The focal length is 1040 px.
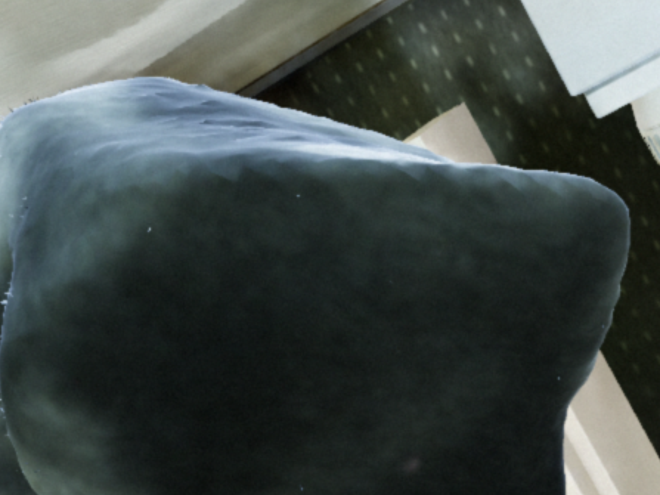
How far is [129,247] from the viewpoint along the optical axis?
4.77 inches

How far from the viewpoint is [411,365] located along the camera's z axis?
0.431 ft

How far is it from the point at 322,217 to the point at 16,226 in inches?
1.56

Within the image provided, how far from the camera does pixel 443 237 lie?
0.121 m

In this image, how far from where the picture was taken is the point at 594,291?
123 mm

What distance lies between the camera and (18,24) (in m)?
0.368

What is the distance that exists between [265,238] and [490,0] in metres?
0.912

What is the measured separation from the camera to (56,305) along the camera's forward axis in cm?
12.2

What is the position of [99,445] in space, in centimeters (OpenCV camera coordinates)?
(-2.7, 2.4, 12.4)

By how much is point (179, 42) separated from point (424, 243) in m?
0.472

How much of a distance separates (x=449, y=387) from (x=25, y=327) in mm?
53

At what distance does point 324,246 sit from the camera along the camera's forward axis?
4.76 inches

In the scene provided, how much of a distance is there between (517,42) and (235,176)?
91.0 centimetres

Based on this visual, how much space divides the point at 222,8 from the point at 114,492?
446mm

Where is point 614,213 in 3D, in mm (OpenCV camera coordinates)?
(32, -4, 117)

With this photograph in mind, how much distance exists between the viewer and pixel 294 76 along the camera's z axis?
42.16 inches

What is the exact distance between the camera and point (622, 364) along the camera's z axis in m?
1.046

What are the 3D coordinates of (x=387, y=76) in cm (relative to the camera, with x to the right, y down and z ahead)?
(5.8, -17.0, 104.0)
